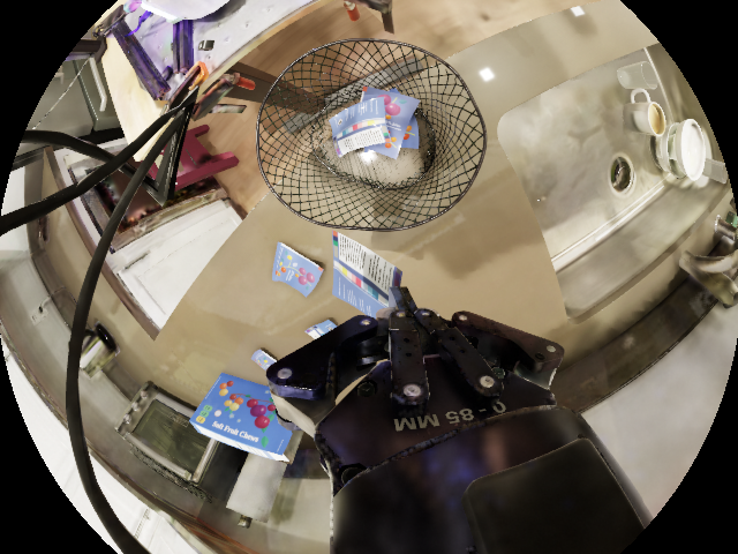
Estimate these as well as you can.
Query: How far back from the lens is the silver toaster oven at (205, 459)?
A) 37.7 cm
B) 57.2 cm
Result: B
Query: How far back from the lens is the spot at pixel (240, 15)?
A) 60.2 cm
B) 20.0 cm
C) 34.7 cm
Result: B
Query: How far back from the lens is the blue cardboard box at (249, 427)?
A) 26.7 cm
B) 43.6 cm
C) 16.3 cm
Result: B
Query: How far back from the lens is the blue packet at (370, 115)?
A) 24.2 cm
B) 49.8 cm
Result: A
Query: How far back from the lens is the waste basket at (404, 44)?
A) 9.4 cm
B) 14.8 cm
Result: B
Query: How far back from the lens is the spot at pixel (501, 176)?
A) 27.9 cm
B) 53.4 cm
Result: A
